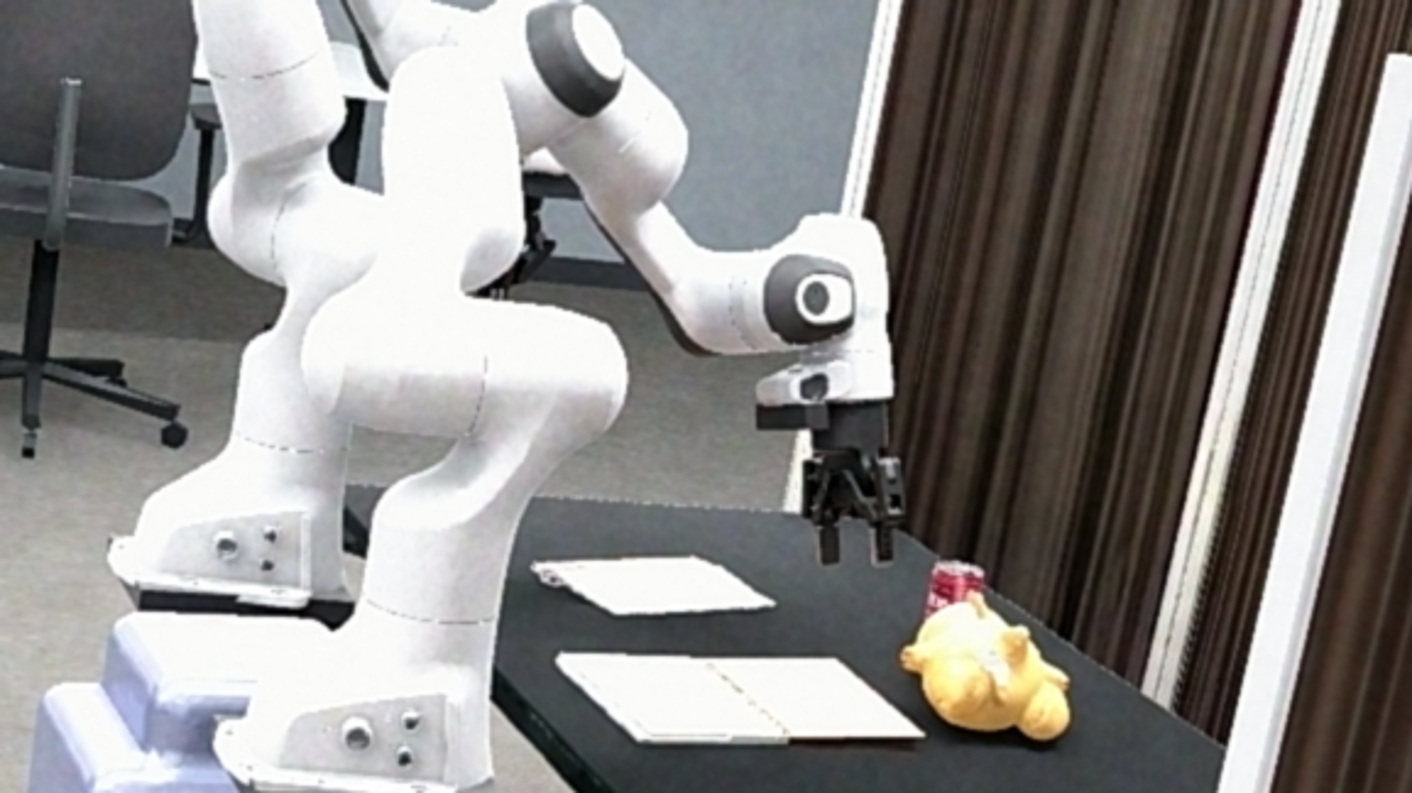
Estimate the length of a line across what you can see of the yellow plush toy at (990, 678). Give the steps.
Real size ≈ 11.1 cm
Edge pixels: (948, 721), (1028, 641)
Apparent size = √((1028 − 948)² + (721 − 641)²) = 113 px
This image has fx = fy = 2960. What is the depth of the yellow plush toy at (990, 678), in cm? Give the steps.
Distance = focal length × real size ÷ apparent size = 2960 × 11.1 ÷ 113 = 290.8 cm
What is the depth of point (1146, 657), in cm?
367.6
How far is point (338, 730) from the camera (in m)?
2.321
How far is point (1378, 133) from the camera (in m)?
1.398
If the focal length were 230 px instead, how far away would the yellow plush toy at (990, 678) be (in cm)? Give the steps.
Distance = focal length × real size ÷ apparent size = 230 × 11.1 ÷ 113 = 22.6 cm
